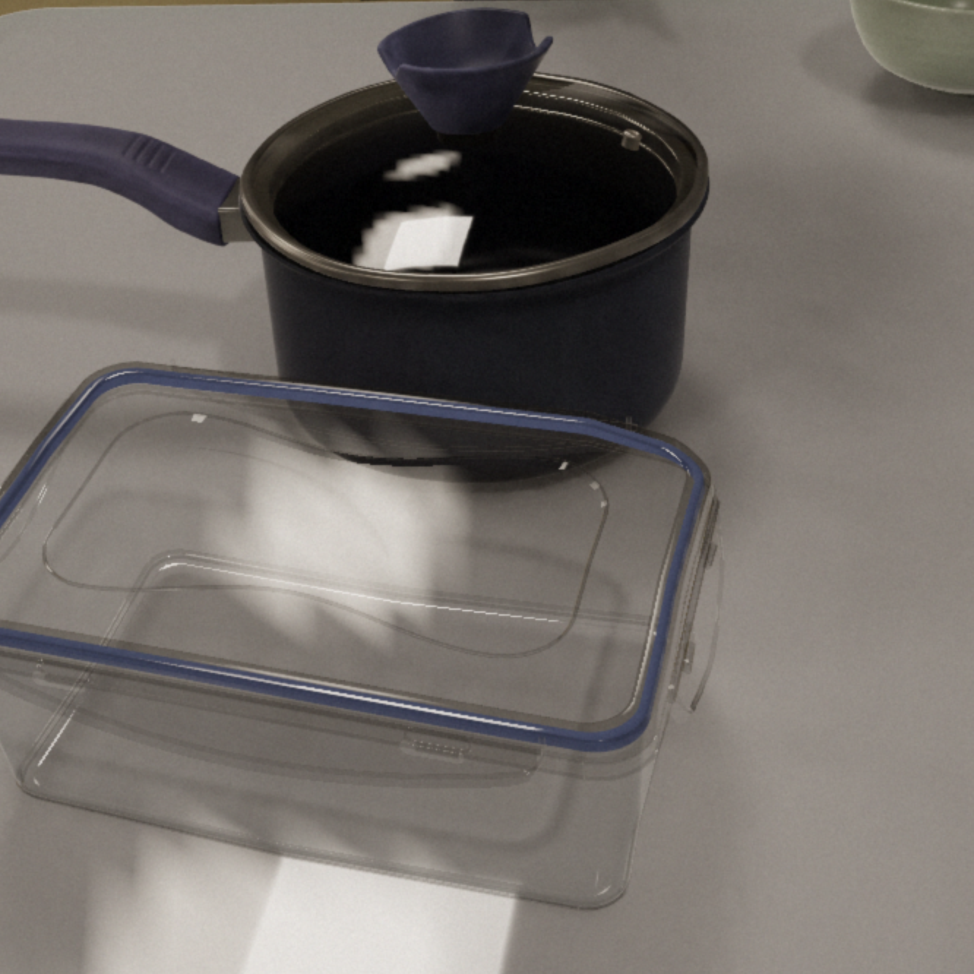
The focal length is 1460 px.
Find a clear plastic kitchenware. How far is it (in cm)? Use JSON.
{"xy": [303, 518], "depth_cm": 40.1}
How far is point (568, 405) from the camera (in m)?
0.499
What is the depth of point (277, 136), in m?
0.555
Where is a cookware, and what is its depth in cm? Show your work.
Position in the image: (459, 130)
Opposite edges: (255, 149), (704, 149)
Span in the image = 704 - 255 = 449 px
Physical span ~ 16.3 cm
Distance from the camera = focal length * physical span / span in the image = 1460 * 16.3 / 449 = 53.0 cm
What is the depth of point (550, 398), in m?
0.494
